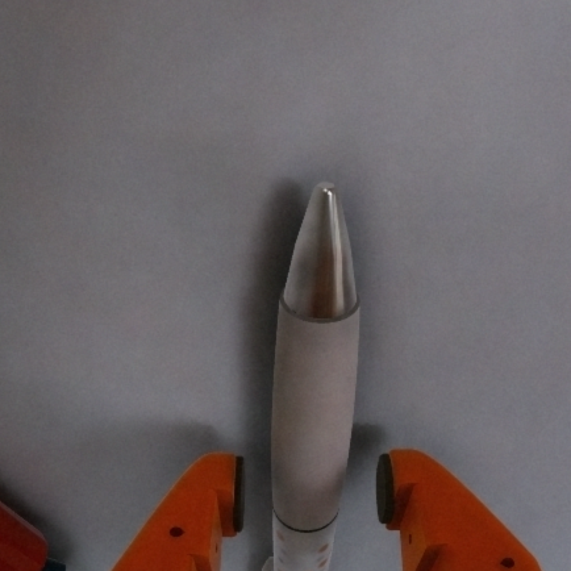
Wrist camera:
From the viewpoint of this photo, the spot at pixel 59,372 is sixty-eight millimetres away.
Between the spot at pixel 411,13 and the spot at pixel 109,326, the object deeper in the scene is the spot at pixel 109,326.
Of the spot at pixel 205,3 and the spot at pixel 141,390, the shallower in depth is the spot at pixel 205,3.
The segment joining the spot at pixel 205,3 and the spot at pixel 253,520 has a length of eighty-nine millimetres.
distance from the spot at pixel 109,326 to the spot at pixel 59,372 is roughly fourteen millimetres
